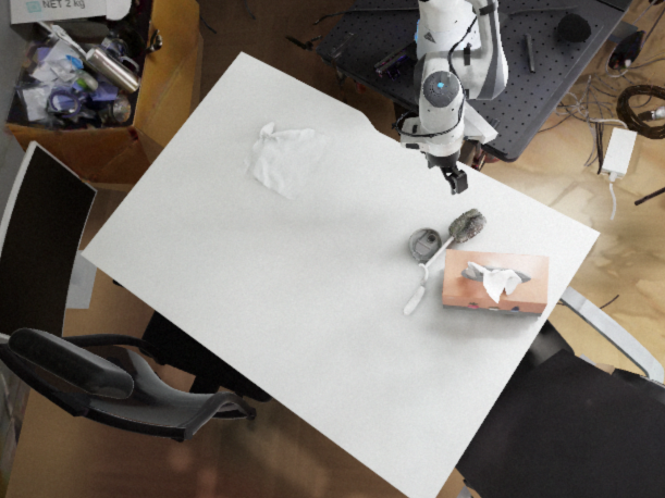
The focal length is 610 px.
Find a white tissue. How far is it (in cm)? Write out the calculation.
Pixel: (290, 170)
Opposite edges: (266, 186), (300, 130)
Size in pixels = sqrt((300 - 266)^2 + (186 - 130)^2) = 66 px
Real size: about 19.3 cm
Depth = focal length * real size / size in pixels = 610 * 19.3 / 66 = 178.4 cm
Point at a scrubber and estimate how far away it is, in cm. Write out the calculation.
Pixel: (466, 224)
Opposite edges: (421, 267), (481, 213)
Size in pixels = sqrt((481 - 421)^2 + (267 - 213)^2) = 81 px
Real size: about 20.4 cm
Depth = focal length * real size / size in pixels = 610 * 20.4 / 81 = 153.6 cm
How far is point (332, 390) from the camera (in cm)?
151.2
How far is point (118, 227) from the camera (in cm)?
178.2
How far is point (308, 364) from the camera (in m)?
1.544
